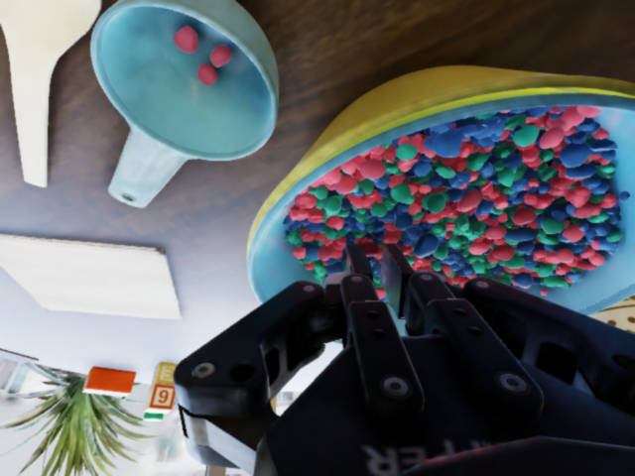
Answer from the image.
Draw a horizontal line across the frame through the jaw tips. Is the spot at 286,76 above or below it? above
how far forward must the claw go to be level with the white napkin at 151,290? 10.6 cm
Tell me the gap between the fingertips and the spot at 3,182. 21.3 cm
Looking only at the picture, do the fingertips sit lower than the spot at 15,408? no
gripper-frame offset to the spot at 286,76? 4.0 cm to the left, then 8.6 cm up, then 0.5 cm forward
